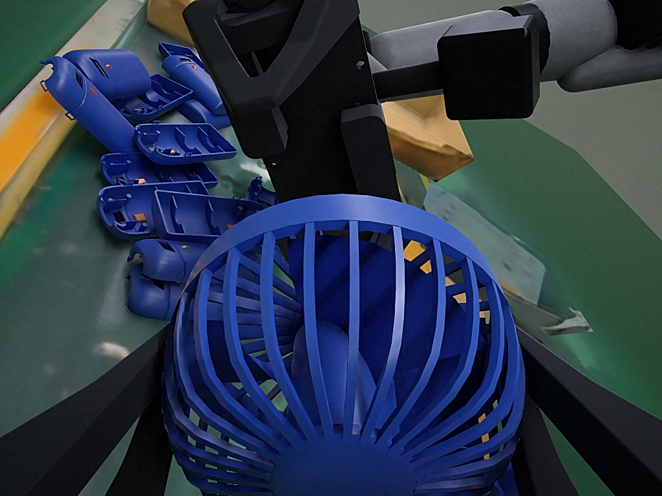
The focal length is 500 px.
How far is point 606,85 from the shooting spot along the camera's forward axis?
1.410 ft

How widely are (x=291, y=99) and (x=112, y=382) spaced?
0.585 ft

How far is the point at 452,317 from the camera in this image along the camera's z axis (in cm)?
10.2

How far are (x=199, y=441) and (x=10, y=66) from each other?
0.384 m

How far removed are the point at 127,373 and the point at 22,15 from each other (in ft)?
1.489

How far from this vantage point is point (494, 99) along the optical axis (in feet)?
0.773

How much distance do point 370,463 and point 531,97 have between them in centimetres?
19.2

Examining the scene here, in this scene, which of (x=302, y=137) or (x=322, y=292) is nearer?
(x=322, y=292)

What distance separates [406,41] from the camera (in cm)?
38.5

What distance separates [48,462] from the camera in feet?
0.243

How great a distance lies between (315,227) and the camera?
0.336 feet

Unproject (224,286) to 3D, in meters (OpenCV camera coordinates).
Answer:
(-0.021, 0.007, 0.097)

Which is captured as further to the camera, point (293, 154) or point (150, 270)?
point (150, 270)

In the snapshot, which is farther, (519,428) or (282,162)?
(282,162)

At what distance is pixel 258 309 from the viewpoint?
0.429 feet

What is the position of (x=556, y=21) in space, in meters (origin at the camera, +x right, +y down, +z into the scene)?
(0.181, -0.181, 0.401)

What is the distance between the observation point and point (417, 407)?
0.409ft

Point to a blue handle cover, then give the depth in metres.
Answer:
(101, 119), 0.370 metres
